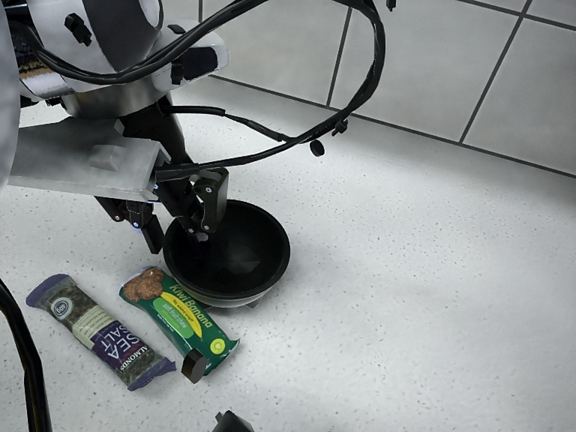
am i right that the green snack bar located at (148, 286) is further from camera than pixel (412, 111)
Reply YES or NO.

NO

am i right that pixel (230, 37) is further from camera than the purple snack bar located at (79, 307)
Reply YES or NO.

YES

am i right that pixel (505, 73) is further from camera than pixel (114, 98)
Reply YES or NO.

YES

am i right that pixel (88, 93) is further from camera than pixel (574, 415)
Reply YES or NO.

NO

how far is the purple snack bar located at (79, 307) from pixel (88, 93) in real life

around 22.3 centimeters

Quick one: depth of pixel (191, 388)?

around 48.6 centimeters

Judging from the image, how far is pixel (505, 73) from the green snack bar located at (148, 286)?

around 51.5 centimeters

